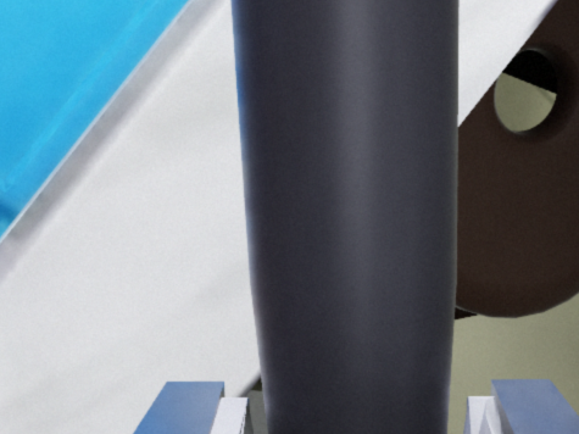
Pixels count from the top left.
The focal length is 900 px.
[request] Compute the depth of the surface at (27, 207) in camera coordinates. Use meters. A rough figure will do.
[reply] 0.17 meters from the camera.
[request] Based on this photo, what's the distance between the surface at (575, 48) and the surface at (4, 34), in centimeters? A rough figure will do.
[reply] Around 47 centimeters.
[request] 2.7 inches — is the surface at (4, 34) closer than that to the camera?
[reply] no
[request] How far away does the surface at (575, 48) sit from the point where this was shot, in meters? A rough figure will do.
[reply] 0.56 meters or so.
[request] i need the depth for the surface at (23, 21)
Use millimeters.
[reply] Close to 161 millimeters.
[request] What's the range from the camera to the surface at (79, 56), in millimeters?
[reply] I'd estimate 166 millimeters.
